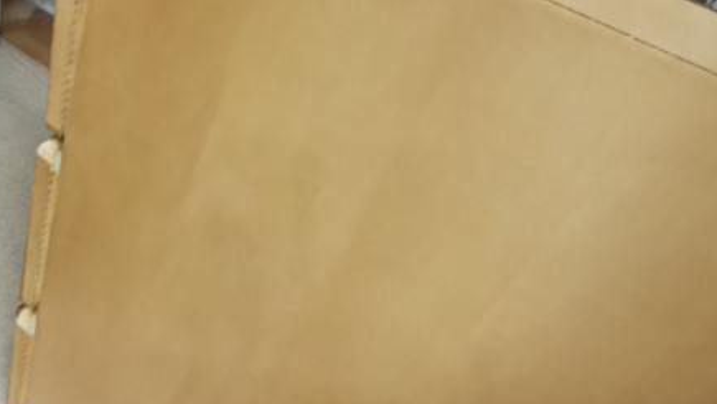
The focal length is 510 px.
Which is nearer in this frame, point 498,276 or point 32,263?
point 498,276

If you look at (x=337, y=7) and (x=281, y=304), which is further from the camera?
(x=281, y=304)

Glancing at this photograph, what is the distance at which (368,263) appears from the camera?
0.34 m

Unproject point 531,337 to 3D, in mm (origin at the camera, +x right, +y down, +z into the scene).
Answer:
(97, 77, 329)

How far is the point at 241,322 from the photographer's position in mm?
397

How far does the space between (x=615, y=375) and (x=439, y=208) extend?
0.437 feet

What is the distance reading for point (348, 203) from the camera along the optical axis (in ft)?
1.05

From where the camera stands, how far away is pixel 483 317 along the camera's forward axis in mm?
332

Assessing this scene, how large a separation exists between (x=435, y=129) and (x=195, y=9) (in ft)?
0.52

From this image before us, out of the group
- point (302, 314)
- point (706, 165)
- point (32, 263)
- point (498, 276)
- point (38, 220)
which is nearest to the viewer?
point (706, 165)

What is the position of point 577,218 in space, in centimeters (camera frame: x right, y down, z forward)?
(10.9, 0.7, 28.7)

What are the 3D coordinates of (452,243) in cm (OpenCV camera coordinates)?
(5.2, 2.3, 31.3)

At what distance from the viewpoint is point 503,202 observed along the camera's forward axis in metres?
0.29

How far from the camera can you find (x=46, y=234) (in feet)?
1.42

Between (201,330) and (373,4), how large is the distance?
295 millimetres

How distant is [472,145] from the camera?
0.926ft

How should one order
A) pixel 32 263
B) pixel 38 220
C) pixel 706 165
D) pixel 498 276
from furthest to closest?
1. pixel 32 263
2. pixel 38 220
3. pixel 498 276
4. pixel 706 165

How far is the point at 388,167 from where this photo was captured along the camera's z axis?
0.988ft

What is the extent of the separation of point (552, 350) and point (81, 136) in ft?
1.14

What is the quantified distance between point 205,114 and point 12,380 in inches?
18.41

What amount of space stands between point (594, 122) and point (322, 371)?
9.97 inches

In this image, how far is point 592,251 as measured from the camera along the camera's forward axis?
293mm

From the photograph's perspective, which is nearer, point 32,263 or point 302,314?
point 302,314
